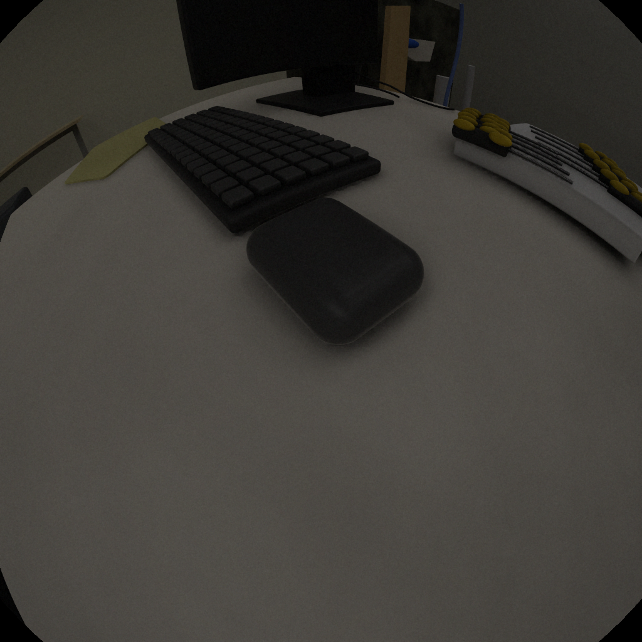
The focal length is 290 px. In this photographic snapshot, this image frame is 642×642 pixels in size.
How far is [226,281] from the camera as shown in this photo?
0.14 metres

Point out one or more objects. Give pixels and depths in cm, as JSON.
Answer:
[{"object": "pale yellow flat sheet", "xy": [93, 168], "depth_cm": 28.4}, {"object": "keyboard", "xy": [254, 164], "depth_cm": 18.1}, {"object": "dark grey rounded block", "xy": [369, 274], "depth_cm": 9.9}]

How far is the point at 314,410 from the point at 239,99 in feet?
1.84

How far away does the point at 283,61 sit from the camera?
26.4cm

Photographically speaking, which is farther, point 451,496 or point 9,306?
point 9,306

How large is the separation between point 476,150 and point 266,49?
0.27 metres

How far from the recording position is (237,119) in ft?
0.84

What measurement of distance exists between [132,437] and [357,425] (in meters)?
0.09

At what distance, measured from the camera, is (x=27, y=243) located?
19.8 cm

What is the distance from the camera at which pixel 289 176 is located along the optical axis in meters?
0.16

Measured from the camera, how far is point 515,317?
118 mm

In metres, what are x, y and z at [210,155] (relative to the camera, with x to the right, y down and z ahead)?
(-0.087, -0.131, 0.194)

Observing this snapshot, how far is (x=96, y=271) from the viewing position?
0.15 metres

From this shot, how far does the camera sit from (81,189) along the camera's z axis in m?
0.25

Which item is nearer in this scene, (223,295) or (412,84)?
(223,295)

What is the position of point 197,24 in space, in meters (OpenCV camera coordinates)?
(-0.130, -0.313, 0.174)

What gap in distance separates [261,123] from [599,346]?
1.068ft
